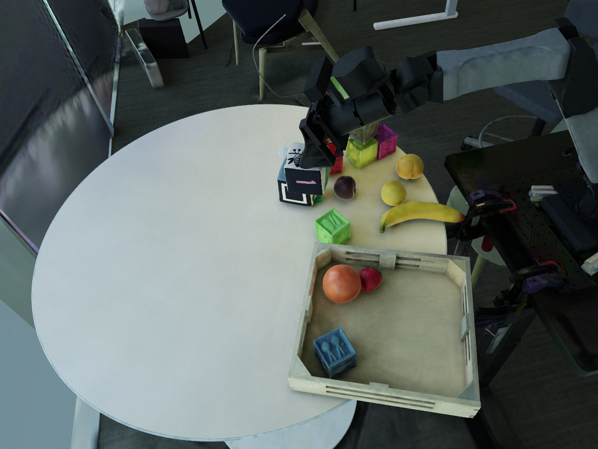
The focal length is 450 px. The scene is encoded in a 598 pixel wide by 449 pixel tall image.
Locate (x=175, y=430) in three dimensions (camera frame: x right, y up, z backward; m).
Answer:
(-0.205, -0.343, -0.747)

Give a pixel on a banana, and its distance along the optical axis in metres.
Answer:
(395, 216), 0.967 metres

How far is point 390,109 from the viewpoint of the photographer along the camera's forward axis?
74.0 cm

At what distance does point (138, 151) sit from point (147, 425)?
73.4cm

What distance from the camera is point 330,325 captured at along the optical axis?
2.764 ft

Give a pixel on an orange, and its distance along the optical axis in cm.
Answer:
[336,279], 82.5 cm

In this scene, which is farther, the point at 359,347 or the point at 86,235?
the point at 86,235

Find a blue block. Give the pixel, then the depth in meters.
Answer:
(336, 352), 0.754 meters

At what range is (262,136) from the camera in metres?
1.223

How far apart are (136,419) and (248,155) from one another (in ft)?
2.210

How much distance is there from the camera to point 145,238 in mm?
1020

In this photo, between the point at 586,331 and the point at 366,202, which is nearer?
the point at 586,331

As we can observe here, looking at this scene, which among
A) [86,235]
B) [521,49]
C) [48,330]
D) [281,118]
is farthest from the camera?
[281,118]

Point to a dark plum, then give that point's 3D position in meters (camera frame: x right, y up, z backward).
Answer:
[344,188], at (0.103, 0.082, -1.014)

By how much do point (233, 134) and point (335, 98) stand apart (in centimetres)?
53.7

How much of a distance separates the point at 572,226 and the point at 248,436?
0.772m

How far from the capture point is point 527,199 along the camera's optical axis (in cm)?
103.4

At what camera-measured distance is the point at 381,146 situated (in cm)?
110.1

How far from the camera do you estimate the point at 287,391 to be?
0.775 m

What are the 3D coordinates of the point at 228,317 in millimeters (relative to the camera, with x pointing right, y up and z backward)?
(-138, -181, -876)

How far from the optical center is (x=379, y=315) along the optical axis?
2.779ft
